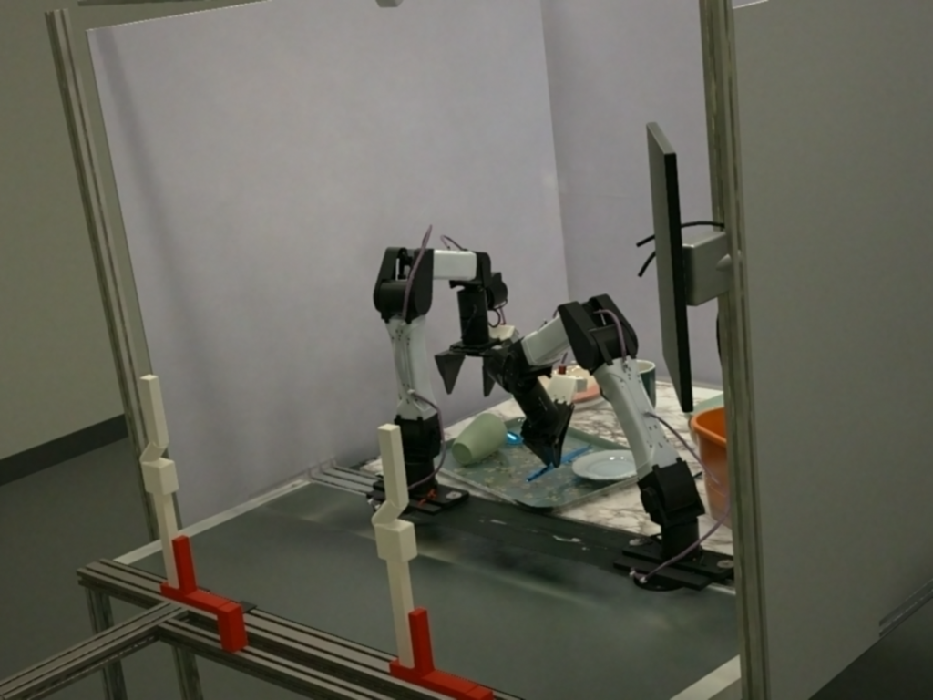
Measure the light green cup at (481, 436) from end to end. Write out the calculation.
Physical size ~ 12.2 cm
Opposite edges: (453, 455), (502, 422)
Size in pixels = sqrt((502 - 453)**2 + (455 - 422)**2) = 59 px
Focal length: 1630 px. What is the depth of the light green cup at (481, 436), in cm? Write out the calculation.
Distance from the camera = focal length * physical size / size in pixels = 1630 * 12.2 / 59 = 337.1 cm
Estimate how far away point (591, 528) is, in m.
2.849
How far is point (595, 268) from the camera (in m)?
3.699
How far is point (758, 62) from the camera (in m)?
2.065
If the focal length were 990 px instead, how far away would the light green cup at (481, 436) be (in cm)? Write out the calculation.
Distance from the camera = focal length * physical size / size in pixels = 990 * 12.2 / 59 = 204.7 cm
